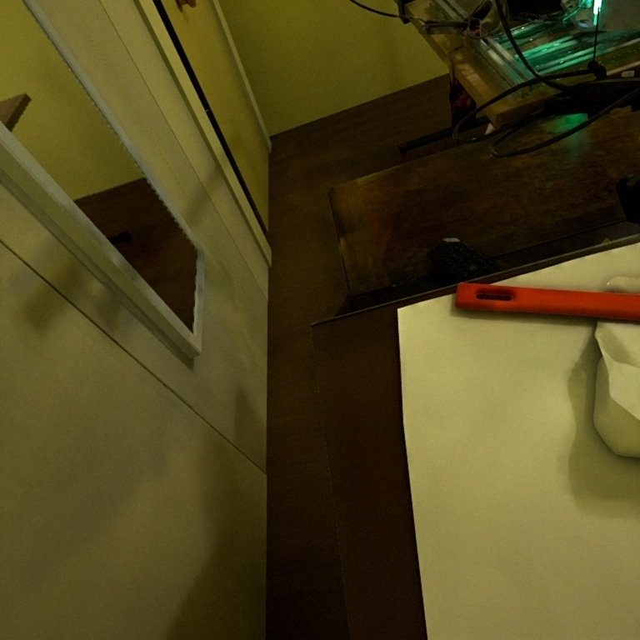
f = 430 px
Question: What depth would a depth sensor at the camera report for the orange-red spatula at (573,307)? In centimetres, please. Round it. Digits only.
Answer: 30

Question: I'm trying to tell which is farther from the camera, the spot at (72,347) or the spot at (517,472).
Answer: spot at (72,347)

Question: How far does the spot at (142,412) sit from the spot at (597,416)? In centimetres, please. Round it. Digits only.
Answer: 78

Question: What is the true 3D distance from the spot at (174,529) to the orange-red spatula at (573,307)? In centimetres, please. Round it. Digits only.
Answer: 84

